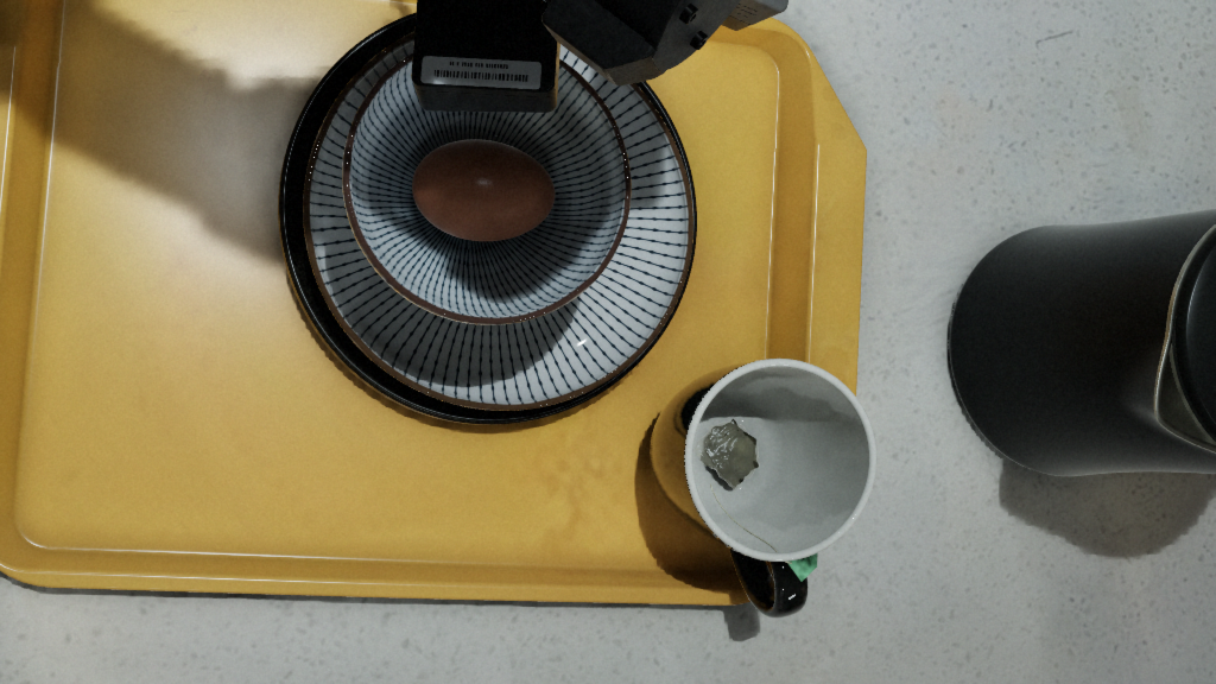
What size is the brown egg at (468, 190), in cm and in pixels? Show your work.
Actual size ≈ 5.9 cm
Edge pixels: (412, 190), (554, 190)
Size in pixels = 554 − 412 = 142 px
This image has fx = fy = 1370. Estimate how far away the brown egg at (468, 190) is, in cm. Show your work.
Distance from the camera = focal length × actual size / size in pixels = 1370 × 5.9 / 142 = 56.9 cm
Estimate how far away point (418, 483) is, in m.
0.655
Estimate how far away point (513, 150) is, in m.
0.569
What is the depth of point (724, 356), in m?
0.700
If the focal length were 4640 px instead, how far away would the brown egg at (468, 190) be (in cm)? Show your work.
Distance from the camera = focal length × actual size / size in pixels = 4640 × 5.9 / 142 = 192.8 cm
